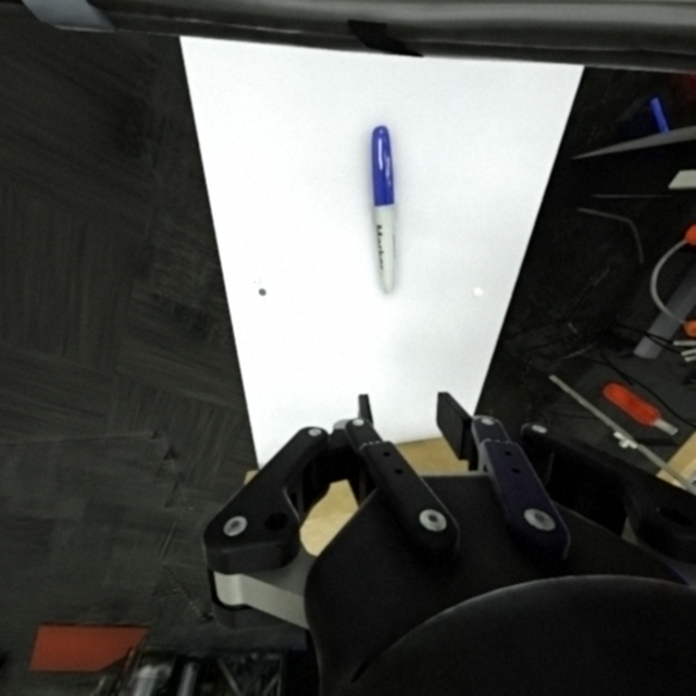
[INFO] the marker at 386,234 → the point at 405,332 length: 110 millimeters.
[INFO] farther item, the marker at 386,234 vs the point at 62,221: The point at 62,221.
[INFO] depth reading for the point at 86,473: 1221 millimeters.
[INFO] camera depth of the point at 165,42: 632 millimeters.
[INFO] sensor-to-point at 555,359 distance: 1163 millimeters.
